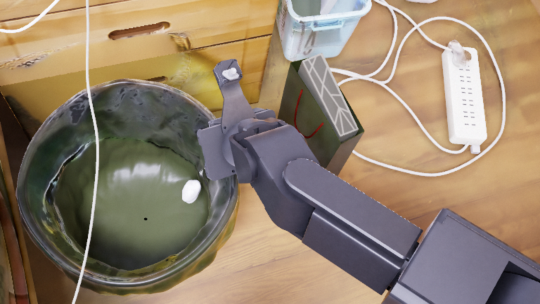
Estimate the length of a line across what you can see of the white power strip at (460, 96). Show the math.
Actual size ≈ 7.1 cm
Edges: (445, 98), (482, 95)
Size in pixels = √((482 - 445)² + (98 - 95)²) = 37 px
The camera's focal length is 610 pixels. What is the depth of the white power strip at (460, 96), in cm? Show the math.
Distance from the camera = focal length × actual size / size in pixels = 610 × 7.1 / 37 = 117.1 cm
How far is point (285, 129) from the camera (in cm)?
66.8
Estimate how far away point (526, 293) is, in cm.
56.0
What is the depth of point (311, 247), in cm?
64.3
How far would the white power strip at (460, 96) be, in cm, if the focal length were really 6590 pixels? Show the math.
Distance from the camera = focal length × actual size / size in pixels = 6590 × 7.1 / 37 = 1264.6 cm
